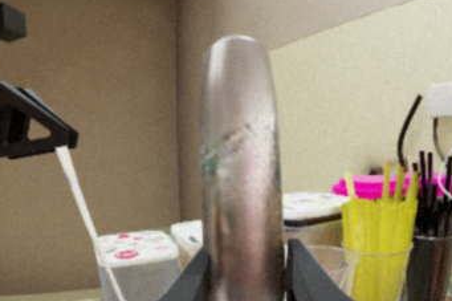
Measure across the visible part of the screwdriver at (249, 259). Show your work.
Real span ≈ 2.1 cm
Edges: (210, 261), (284, 258)
Span in pixels = √((284 - 210)² + (261 - 258)²) = 74 px
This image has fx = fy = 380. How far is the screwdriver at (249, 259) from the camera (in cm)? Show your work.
Distance from the camera = focal length × real span / span in pixels = 380 × 2.1 / 74 = 10.8 cm
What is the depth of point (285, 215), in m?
0.468
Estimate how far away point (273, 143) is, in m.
0.110
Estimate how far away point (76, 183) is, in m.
0.303
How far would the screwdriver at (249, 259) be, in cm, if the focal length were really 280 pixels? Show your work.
Distance from the camera = focal length × real span / span in pixels = 280 × 2.1 / 74 = 7.9 cm
